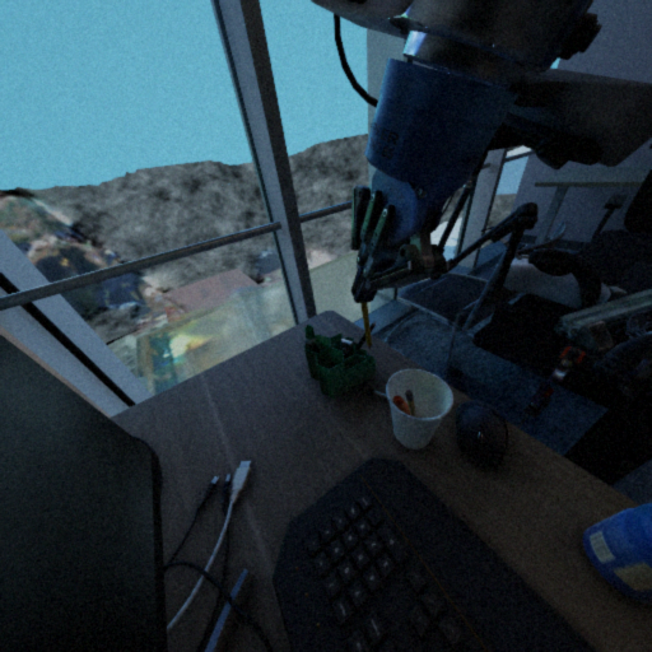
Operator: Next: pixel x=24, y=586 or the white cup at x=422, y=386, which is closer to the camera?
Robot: pixel x=24, y=586
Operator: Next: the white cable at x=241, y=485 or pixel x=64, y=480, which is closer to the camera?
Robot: pixel x=64, y=480
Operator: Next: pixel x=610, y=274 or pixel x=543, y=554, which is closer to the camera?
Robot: pixel x=543, y=554
